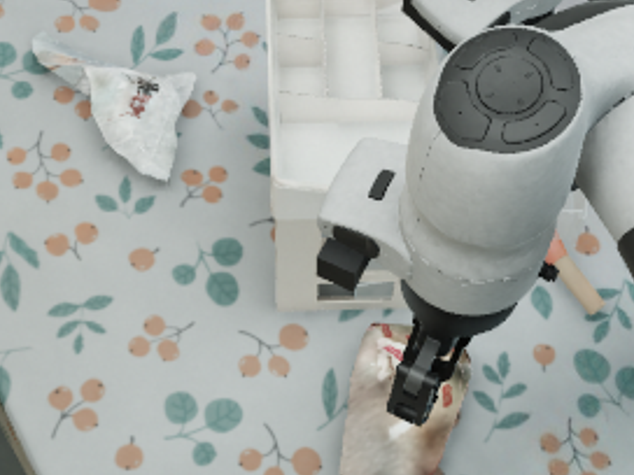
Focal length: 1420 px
- Estimate how far from the lens the point at (614, 420) is. No need to be exact.
- 4 ft.
- What depth does the camera see the point at (360, 441) at? No need to be exact.
- 4 ft.
- If I'm looking through this camera, how far away is the point at (43, 371)? No need to be exact.
- 4 ft.
- In terms of distance to the camera, which is greater: the point at (427, 443) or the point at (607, 122)?
- The point at (427, 443).
- Now find how far the point at (336, 131) is from the point at (43, 371). No need to be exact.
- 1 ft.
